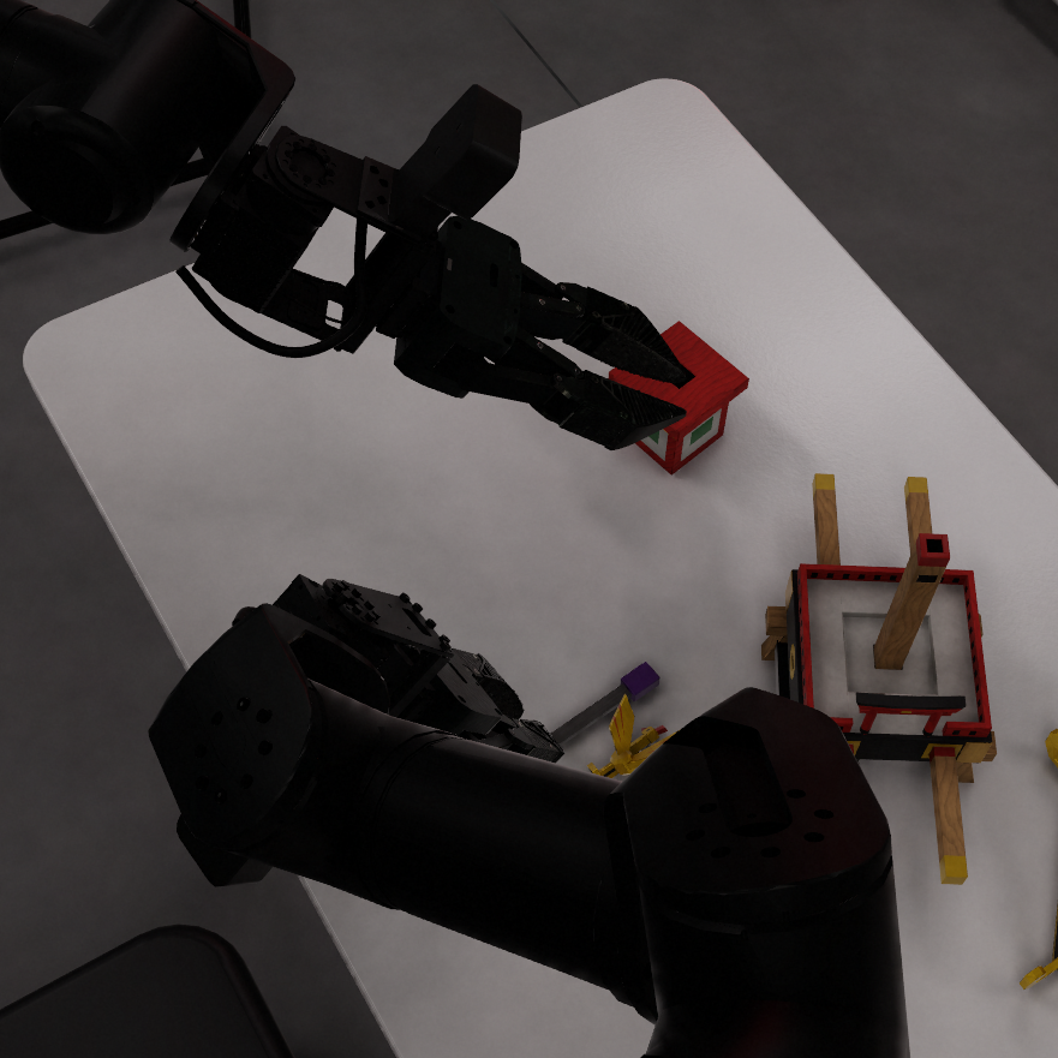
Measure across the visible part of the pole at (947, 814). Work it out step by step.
Actual size ~ 8.4 cm
Opposite edges: (942, 747), (954, 884)
Apparent size = sqrt((954 - 942)**2 + (884 - 747)**2) = 138 px
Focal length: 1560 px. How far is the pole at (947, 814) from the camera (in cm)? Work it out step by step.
Depth = focal length * actual size / apparent size = 1560 * 8.4 / 138 = 95.0 cm
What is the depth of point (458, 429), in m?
1.133
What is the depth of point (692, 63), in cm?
252.4
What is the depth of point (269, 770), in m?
0.608
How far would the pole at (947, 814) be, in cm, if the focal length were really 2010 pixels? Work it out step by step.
Depth = focal length * actual size / apparent size = 2010 * 8.4 / 138 = 122.3 cm
